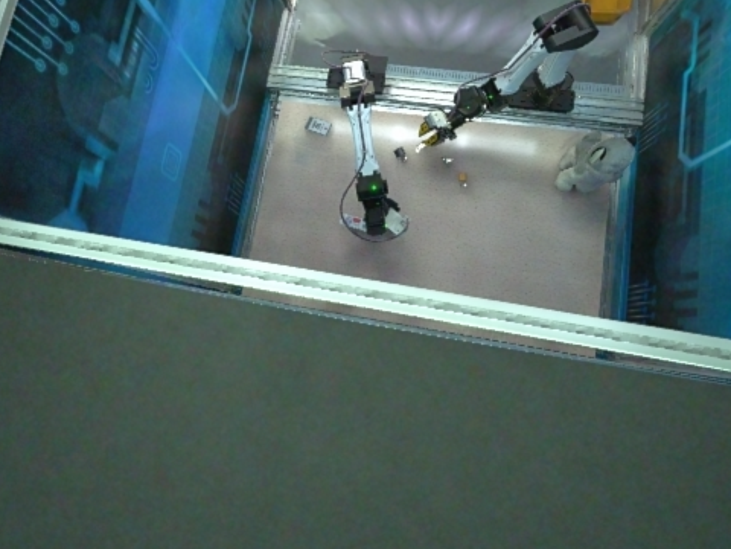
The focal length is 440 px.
Question: Compute the depth of the spot at (293, 237) in camera coordinates. Measure in cm. No need to be exact.
Answer: 144cm.

Question: Seen from the camera, which is farther off, the spot at (719, 26) or the spot at (40, 75)?
Answer: The spot at (719, 26).

Question: The spot at (293, 237) is how far from the spot at (372, 75)? Measure in cm. No need to be exact.
Answer: 62cm.

Question: camera to the spot at (124, 118) distance pls
Measure in cm. No need to be exact.
Answer: 80cm.

